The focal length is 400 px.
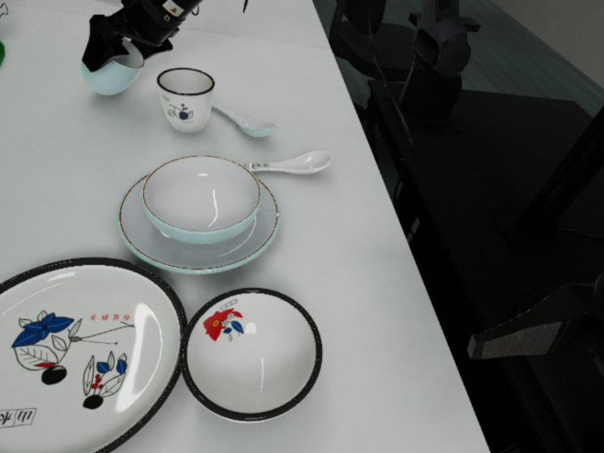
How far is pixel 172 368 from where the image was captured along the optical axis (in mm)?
347

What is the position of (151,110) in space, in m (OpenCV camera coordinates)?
(-0.231, -0.179, 0.628)

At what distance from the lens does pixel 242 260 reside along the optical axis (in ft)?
1.42

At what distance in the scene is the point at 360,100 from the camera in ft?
7.63

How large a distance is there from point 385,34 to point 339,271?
165.1cm

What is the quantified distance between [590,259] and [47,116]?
793 mm

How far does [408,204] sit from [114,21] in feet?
1.90

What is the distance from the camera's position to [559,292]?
26.1 cm

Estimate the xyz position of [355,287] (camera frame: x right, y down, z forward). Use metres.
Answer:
(0.061, 0.068, 0.454)

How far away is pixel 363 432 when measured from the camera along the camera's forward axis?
35.0 centimetres

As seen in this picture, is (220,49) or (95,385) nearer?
(95,385)

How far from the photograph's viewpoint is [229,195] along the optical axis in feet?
1.64

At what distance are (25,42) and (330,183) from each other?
0.59m

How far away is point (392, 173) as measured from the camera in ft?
6.17

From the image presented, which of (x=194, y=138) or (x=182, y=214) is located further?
(x=194, y=138)

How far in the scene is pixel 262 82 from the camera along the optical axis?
744mm

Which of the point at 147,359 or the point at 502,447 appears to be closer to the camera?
the point at 147,359
